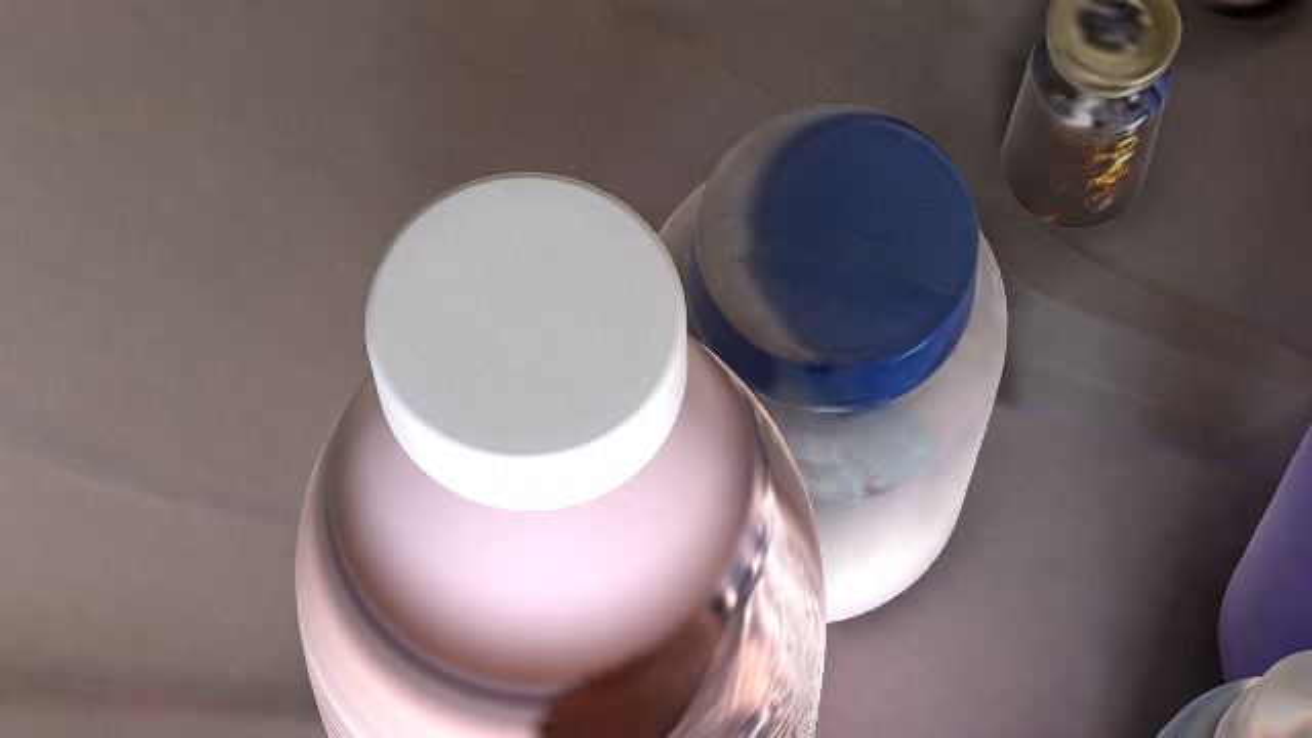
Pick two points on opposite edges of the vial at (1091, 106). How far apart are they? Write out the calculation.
Physical span ≈ 2.3 cm
Edges: (1021, 87), (1158, 124)
Apparent span = √((1158 - 1021)² + (124 - 87)²) = 142 px
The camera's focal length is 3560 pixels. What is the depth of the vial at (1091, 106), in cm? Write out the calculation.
Depth = focal length × physical span / apparent span = 3560 × 2.3 / 142 = 57.7 cm
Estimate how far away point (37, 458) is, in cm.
57.9
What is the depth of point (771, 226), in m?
0.499
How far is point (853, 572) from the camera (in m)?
0.549
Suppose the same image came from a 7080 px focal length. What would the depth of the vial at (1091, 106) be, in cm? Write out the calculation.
Depth = focal length × physical span / apparent span = 7080 × 2.3 / 142 = 114.7 cm
